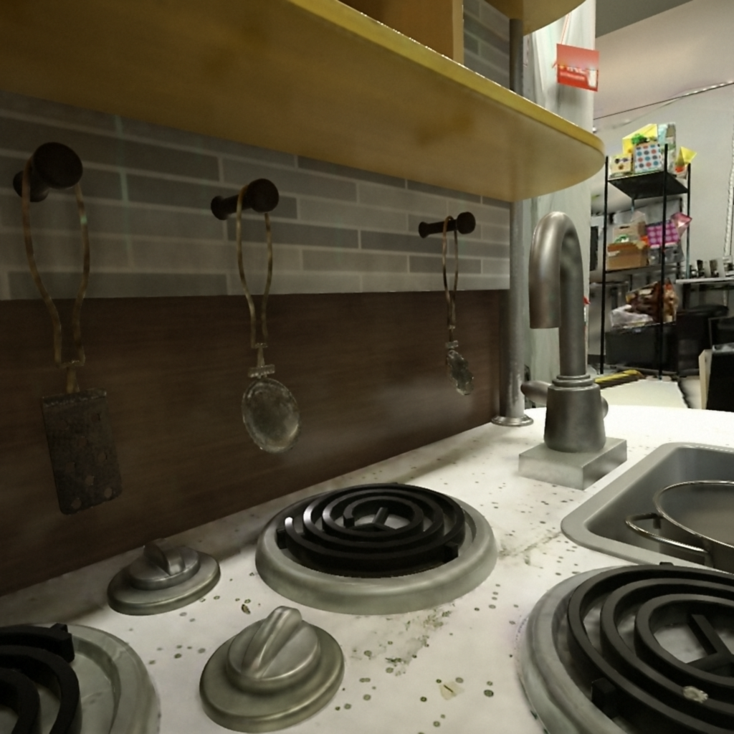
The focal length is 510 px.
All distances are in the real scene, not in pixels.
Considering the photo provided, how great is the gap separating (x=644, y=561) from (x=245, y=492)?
242 mm

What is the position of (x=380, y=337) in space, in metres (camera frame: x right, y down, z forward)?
(0.011, -0.025, 0.436)

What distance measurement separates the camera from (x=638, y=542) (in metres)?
0.364

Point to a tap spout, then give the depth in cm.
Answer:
(561, 304), 39.4 cm

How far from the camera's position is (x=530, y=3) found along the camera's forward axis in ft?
1.578

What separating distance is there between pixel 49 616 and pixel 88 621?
0.021m

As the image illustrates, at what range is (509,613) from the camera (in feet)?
0.737

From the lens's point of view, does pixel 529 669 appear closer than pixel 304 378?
Yes

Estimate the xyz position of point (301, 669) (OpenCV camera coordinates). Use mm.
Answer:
(-23, 107, 180)

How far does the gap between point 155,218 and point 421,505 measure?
8.79 inches

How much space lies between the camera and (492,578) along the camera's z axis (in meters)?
0.253

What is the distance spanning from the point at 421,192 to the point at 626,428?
32.1 cm

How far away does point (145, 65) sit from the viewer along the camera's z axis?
0.668 feet

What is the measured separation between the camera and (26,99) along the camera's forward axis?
0.228m

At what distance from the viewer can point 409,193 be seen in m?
0.416

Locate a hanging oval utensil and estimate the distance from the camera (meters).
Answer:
(260, 400), 0.290 meters

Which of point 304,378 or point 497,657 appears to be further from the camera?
point 304,378

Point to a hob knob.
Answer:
[293,655]

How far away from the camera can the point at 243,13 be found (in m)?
0.170

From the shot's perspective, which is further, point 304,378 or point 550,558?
point 304,378
